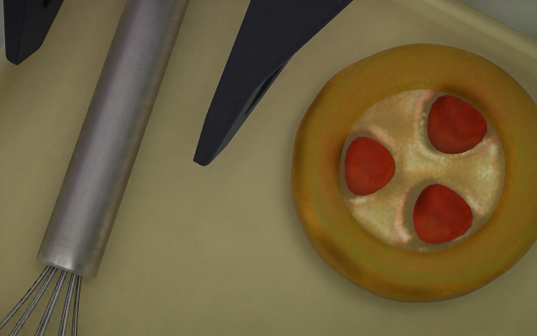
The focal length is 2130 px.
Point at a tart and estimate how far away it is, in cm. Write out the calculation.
Pixel: (452, 167)
Endpoints: (413, 43), (413, 303)
Apparent size = 303 - 43 = 260 px
True size: about 7.3 cm
Depth = focal length * true size / apparent size = 2130 * 7.3 / 260 = 59.8 cm
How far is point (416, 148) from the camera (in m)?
0.595
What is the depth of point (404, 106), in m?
0.598
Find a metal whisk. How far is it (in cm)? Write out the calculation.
Pixel: (94, 160)
Endpoints: (71, 157), (128, 179)
Apparent size = sqrt((128 - 71)^2 + (179 - 157)^2) = 61 px
True size: about 1.8 cm
Depth = focal length * true size / apparent size = 2130 * 1.8 / 61 = 62.9 cm
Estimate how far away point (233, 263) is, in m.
0.618
